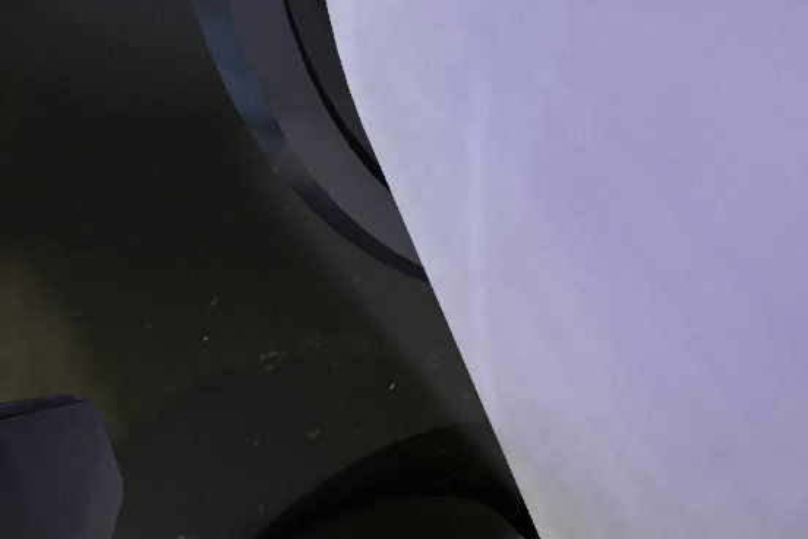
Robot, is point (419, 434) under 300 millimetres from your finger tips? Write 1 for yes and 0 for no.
1

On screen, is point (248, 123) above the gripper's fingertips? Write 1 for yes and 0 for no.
1

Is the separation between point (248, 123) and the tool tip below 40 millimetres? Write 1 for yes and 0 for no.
0

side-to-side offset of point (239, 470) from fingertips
Left by 45 millimetres

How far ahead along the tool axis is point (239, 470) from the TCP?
85 millimetres

